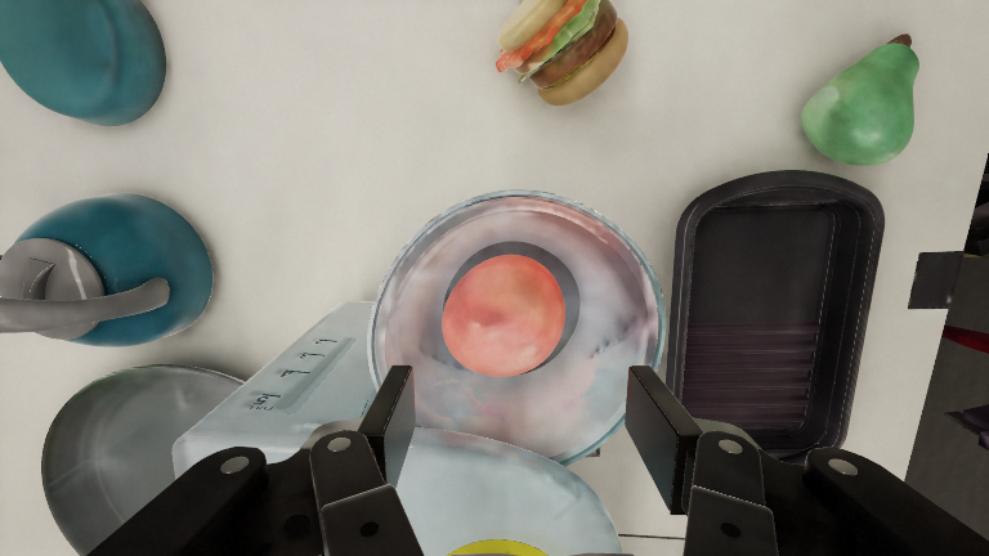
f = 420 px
[request] I need to know whether the red toy at (508, 323) is less than 18 millimetres from the hand's fingertips. Reply YES or NO.
[reply] NO
[request] How should I move, left or right, to get my gripper in line with the toy hamburger?
[reply] right
[request] Is the teal kettle at (155, 259) to your left, gripper-wise? Reply YES or NO.
[reply] YES
